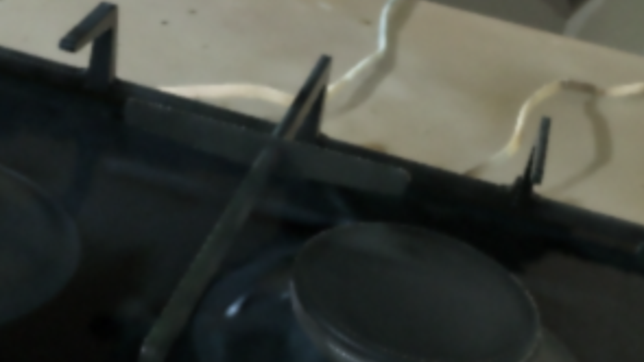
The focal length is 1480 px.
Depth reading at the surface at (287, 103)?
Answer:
about 833 mm
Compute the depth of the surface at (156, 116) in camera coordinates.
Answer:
about 581 mm
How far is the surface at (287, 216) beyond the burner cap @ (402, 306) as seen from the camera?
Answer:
about 110 mm
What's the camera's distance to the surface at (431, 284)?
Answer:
about 548 mm
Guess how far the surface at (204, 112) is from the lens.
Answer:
about 695 mm
